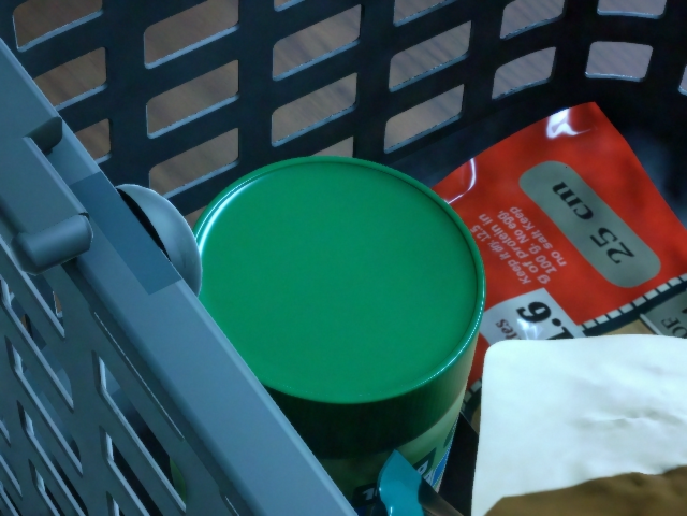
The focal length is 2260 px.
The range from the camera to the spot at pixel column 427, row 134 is 59.4 cm.
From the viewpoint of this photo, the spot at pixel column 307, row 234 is 49.4 cm away.
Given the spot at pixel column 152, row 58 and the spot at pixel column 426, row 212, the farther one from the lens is the spot at pixel column 152, row 58.
